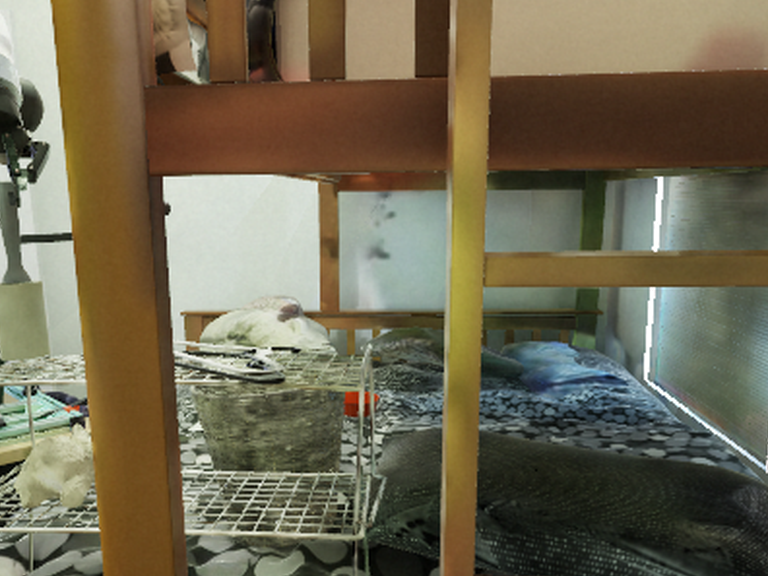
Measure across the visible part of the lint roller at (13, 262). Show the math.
True size ≈ 23.3 cm
Edges: (3, 180), (26, 358)
Apparent size = √((26 - 3)² + (358 - 180)²) = 179 px
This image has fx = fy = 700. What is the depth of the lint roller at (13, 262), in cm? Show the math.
Depth = focal length · true size / apparent size = 700 · 23.3 / 179 = 91.1 cm
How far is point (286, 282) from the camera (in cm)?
284.9
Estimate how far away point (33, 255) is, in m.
2.676
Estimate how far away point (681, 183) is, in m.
1.958
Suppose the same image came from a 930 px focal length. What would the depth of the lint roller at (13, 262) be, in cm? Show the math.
Depth = focal length · true size / apparent size = 930 · 23.3 / 179 = 121.1 cm
